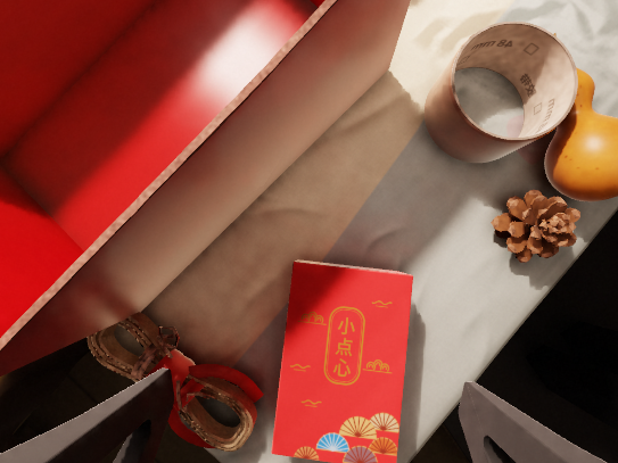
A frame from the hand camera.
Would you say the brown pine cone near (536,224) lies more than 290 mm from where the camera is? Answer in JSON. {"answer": false}
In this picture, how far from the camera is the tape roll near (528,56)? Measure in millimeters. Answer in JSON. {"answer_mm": 219}
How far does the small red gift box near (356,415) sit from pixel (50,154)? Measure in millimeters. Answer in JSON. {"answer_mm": 299}
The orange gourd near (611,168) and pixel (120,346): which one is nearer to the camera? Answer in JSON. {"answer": "orange gourd near (611,168)"}
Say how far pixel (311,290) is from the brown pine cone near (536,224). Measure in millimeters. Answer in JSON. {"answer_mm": 159}
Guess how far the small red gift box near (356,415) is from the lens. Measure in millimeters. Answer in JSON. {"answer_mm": 194}
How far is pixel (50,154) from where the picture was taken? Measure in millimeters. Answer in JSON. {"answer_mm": 246}
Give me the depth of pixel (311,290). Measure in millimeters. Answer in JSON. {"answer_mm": 199}
